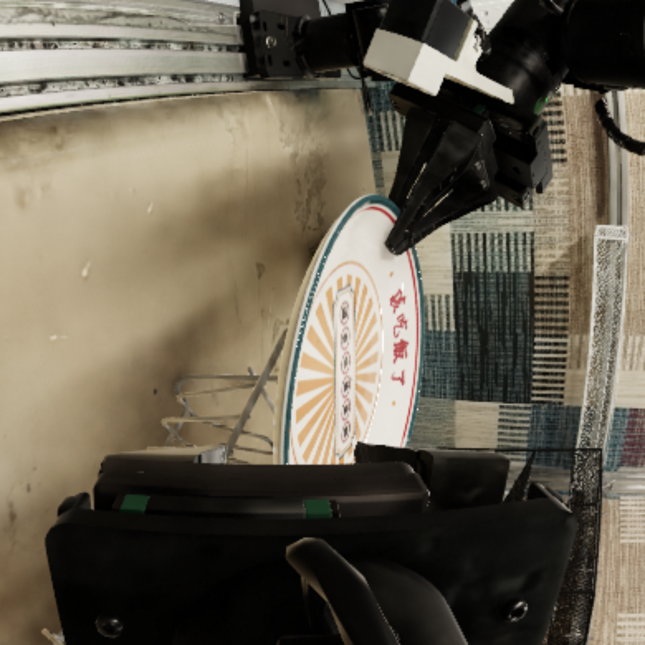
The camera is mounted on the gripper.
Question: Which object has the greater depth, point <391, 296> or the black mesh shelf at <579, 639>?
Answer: the black mesh shelf at <579, 639>

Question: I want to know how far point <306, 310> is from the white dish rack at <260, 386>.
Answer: about 13.7cm

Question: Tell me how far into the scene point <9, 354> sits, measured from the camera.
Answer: about 29.1cm

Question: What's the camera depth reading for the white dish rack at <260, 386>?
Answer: about 33.4cm

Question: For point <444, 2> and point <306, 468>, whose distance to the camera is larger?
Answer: point <444, 2>

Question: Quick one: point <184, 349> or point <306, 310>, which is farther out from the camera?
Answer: point <184, 349>

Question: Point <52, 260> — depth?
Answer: about 31.7cm

